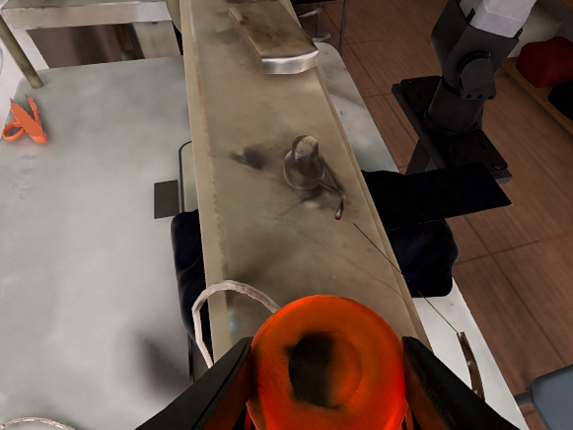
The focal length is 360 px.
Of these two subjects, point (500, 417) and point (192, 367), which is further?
point (192, 367)

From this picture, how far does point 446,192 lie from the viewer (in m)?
0.345

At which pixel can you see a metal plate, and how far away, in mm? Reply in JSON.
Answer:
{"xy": [255, 28], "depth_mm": 214}

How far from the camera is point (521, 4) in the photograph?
0.340 meters

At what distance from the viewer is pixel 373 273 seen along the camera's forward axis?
136 mm

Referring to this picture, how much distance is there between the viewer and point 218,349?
5.31 inches

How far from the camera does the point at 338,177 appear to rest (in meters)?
0.164

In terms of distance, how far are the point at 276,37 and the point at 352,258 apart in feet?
0.458

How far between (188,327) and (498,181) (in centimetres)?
40.3

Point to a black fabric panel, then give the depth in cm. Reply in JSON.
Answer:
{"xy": [442, 183], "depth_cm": 35.1}

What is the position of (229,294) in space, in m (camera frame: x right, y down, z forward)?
(-0.021, 0.030, 0.137)

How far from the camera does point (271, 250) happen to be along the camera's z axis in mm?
144

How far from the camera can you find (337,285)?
133 mm

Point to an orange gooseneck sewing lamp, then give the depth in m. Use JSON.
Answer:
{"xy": [345, 372], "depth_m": 0.083}

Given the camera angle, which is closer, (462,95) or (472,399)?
(472,399)

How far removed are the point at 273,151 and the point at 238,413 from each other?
0.122 metres

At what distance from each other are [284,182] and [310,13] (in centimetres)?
168.1

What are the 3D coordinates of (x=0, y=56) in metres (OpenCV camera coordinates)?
(-0.234, -0.130, 0.311)

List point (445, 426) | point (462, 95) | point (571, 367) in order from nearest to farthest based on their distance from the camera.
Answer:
point (445, 426) → point (462, 95) → point (571, 367)

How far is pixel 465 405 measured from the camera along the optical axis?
0.192ft
